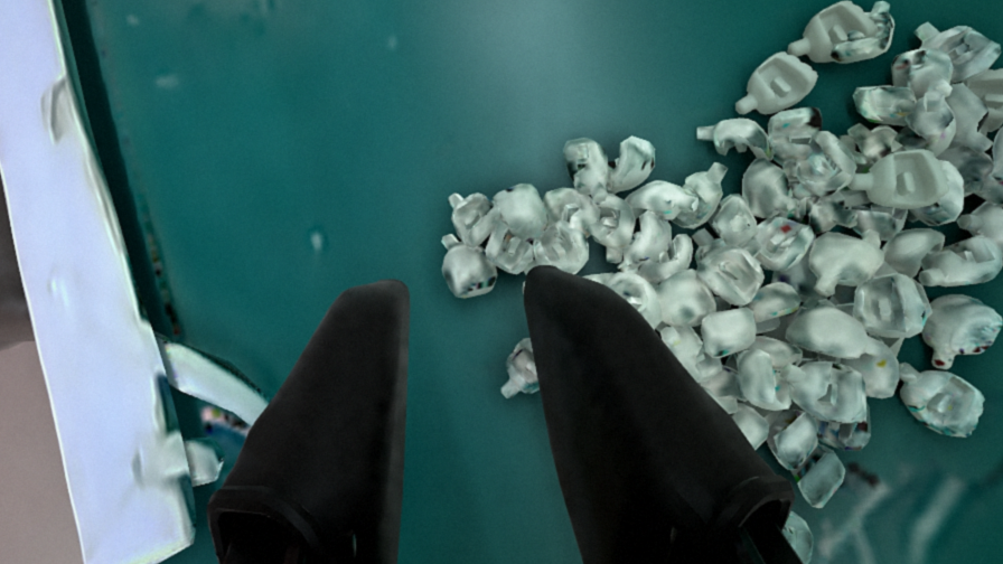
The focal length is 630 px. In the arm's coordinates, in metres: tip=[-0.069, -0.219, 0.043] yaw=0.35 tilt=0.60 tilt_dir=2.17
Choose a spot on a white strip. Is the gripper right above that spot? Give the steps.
White strip: pixel (30, 68)
Going straight down, the gripper lands at: (482, 274)
Error right in the picture ≈ -0.115 m
Error up in the picture ≈ 0.055 m
Picture right, in the arm's axes = (cos(yaw), sin(yaw)) = (cos(0.35), sin(0.35)) = (0.939, 0.343)
Picture up, in the arm's axes = (-sin(yaw), cos(yaw)) = (-0.343, 0.939)
Move = error right × picture right + error up × picture up = -0.115 × (0.939, 0.343) + 0.055 × (-0.343, 0.939) = (-0.127, 0.012) m
Target = tip + move = (-0.069, -0.219) + (-0.127, 0.012) = (-0.196, -0.207) m
Distance to move = √((-0.127)² + 0.012²) = 0.128 m
Lined up (within 0.02 m)? 0.128 ≥ 0.02, so no
